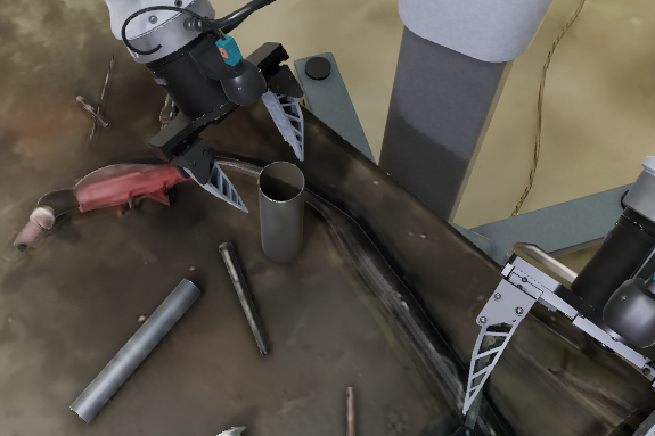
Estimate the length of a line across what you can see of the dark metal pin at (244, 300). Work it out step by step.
Actual span ≈ 11.7 cm
Opposite edges: (223, 242), (264, 355)
Span in the image = √((264 − 223)² + (355 − 242)²) = 120 px
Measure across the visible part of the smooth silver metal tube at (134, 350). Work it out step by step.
Actual span ≈ 15.7 cm
Opposite edges: (78, 415), (194, 284)
Span in the image = √((194 − 78)² + (415 − 284)²) = 175 px
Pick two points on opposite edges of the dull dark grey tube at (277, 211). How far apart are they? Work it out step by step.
Actual span ≈ 4.0 cm
Opposite edges: (260, 211), (303, 211)
Span in the image = 303 − 260 = 43 px
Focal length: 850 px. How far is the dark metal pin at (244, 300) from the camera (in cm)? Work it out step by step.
Distance from the camera = focal length × actual span ÷ span in the image = 850 × 11.7 ÷ 120 = 82.9 cm
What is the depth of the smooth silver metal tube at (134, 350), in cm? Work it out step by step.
Distance from the camera = focal length × actual span ÷ span in the image = 850 × 15.7 ÷ 175 = 76.3 cm
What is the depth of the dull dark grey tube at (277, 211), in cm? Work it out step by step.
Distance from the camera = focal length × actual span ÷ span in the image = 850 × 4.0 ÷ 43 = 79.1 cm
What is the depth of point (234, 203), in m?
0.725
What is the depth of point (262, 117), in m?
0.937
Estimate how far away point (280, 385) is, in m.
0.780
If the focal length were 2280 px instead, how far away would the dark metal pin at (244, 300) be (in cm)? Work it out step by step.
Distance from the camera = focal length × actual span ÷ span in the image = 2280 × 11.7 ÷ 120 = 222.3 cm
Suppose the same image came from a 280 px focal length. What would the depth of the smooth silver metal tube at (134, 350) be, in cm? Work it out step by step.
Distance from the camera = focal length × actual span ÷ span in the image = 280 × 15.7 ÷ 175 = 25.1 cm
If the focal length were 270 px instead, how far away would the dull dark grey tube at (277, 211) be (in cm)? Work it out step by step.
Distance from the camera = focal length × actual span ÷ span in the image = 270 × 4.0 ÷ 43 = 25.1 cm
